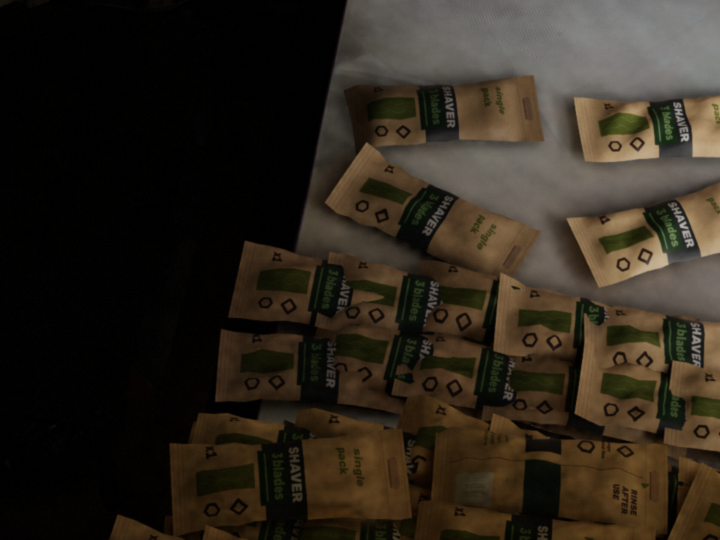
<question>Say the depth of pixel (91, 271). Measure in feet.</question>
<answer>6.2</answer>
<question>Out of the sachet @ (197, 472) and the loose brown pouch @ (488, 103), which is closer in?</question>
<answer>sachet</answer>
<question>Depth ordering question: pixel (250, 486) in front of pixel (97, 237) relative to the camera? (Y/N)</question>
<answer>Y</answer>
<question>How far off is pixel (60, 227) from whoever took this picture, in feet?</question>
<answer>6.3</answer>
